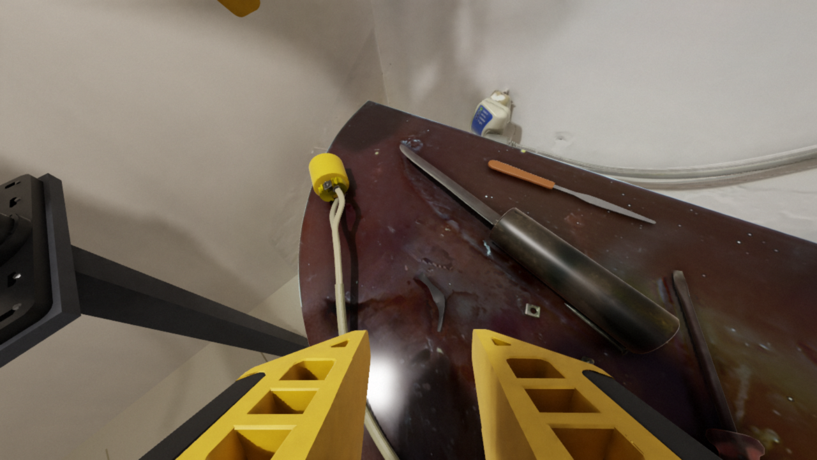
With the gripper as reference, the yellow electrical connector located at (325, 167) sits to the left.
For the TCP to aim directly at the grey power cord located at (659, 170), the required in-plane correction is three hundred four millimetres right and seventeen millimetres up.
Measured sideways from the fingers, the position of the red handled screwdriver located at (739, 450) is one hundred forty-eight millimetres right.
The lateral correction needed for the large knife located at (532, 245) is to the right.
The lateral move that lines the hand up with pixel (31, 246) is three hundred twenty millimetres left.
